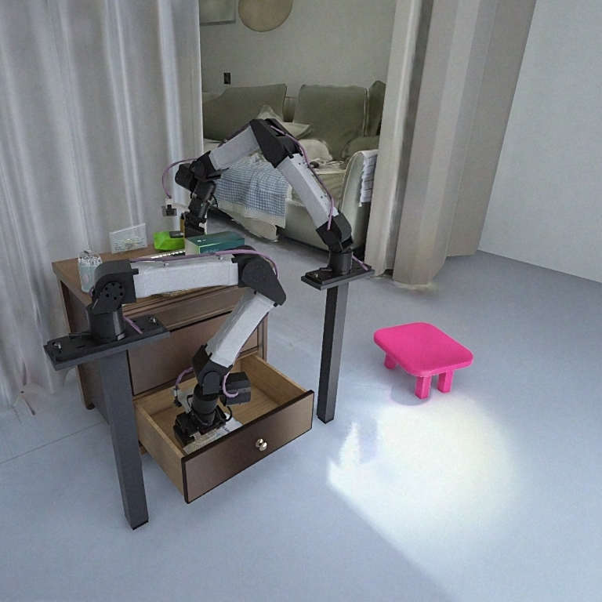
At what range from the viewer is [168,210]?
129.8cm

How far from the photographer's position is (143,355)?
1.07m

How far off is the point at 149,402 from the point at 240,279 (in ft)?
1.87

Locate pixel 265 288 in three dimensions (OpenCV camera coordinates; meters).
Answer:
(-0.072, -0.025, 0.891)

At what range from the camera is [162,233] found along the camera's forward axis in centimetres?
137.0

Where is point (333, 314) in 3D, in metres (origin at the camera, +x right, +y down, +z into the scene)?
(0.092, 0.039, 1.241)

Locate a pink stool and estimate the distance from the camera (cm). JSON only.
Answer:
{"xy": [427, 350], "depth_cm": 156.0}

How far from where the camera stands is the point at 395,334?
5.436 ft

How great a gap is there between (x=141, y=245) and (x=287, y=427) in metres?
0.70

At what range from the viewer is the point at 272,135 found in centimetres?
111.1

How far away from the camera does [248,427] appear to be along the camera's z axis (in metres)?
1.04

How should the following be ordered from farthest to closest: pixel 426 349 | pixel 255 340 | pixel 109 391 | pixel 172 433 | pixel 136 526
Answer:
1. pixel 426 349
2. pixel 255 340
3. pixel 172 433
4. pixel 136 526
5. pixel 109 391

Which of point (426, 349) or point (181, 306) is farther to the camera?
point (426, 349)

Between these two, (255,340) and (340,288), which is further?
(255,340)

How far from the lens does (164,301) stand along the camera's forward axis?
1.04 meters

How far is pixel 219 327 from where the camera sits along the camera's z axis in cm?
120.5

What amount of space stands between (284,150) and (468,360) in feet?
3.11

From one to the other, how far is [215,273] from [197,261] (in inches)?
1.65
